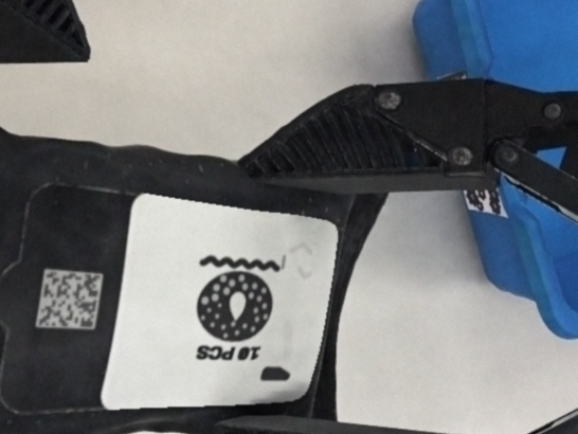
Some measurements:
What is the true 3D distance from point (123, 249) to the black packet at (131, 337)? A rough figure will do. Don't use digits. two centimetres
How far does the camera sit from point (76, 208)? A rough figure will do. Don't use digits. eighteen centimetres
depth of the black packet at (131, 337)
A rough figure will do. Don't use digits. nineteen centimetres
How far from the camera would you say point (187, 242) is? A rough figure will do. Don't use digits. twenty centimetres
What depth does the camera see point (123, 249) at? A rough figure will do. Don't use digits. nineteen centimetres
